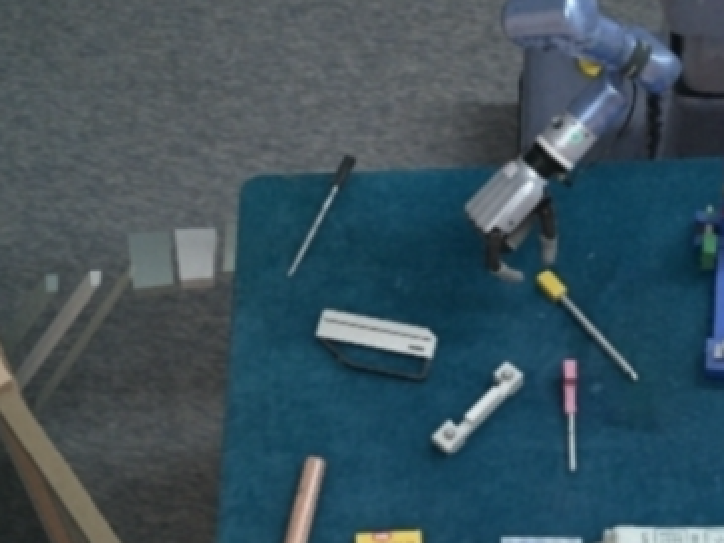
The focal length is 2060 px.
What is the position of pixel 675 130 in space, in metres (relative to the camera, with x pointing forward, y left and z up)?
(2.960, -0.450, 0.203)

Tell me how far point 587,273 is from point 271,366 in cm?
44.2

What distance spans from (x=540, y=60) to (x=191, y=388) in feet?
2.68

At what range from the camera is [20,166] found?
12.430ft

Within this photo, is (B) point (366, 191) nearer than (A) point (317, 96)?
Yes

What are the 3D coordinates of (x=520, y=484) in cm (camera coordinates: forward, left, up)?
(261.8, -20.0, -26.9)

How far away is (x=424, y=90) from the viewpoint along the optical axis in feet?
12.53

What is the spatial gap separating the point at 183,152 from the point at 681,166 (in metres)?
1.21

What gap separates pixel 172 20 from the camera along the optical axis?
12.924ft

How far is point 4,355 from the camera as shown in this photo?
11.082 feet

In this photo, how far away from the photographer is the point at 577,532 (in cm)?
258.0

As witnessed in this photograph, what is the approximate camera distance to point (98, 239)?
3.70m

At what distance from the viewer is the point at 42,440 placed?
151.5 cm

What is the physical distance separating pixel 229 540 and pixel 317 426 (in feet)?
0.62

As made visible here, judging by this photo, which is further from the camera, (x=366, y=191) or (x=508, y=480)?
(x=366, y=191)

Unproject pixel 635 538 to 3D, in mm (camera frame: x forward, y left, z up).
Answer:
(2501, -330, -322)

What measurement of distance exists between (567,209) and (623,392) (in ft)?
0.94

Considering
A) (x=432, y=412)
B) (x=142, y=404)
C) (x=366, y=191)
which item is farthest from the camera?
(x=142, y=404)

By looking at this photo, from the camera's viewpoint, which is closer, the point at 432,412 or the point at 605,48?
the point at 605,48

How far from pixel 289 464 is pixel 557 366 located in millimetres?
373

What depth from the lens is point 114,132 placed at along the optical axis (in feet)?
12.52

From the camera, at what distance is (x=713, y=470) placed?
2611 mm

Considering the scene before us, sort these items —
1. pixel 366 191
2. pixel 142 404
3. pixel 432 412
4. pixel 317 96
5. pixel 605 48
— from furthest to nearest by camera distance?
1. pixel 317 96
2. pixel 142 404
3. pixel 366 191
4. pixel 432 412
5. pixel 605 48
